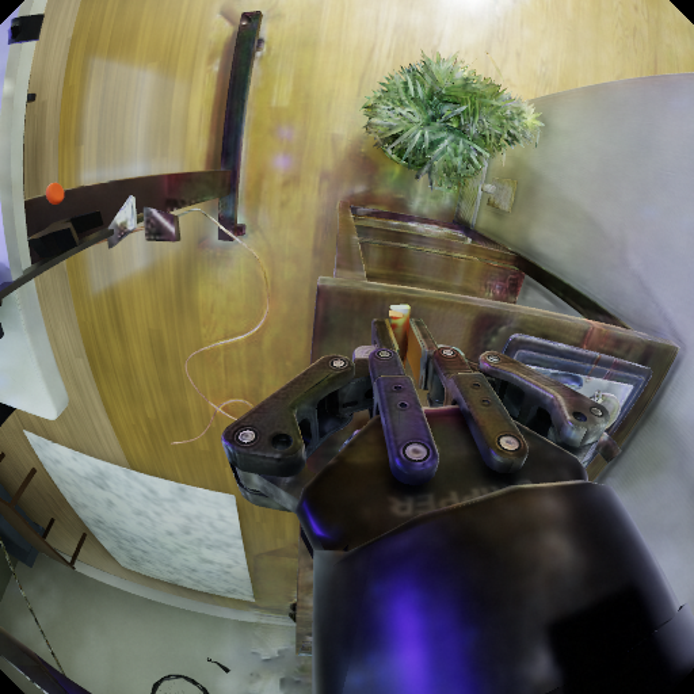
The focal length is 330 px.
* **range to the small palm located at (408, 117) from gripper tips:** 41.5 cm
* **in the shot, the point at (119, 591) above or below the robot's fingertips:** below
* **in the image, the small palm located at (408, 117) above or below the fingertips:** above
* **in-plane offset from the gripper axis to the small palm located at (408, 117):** right: 7.7 cm and up: 19.7 cm
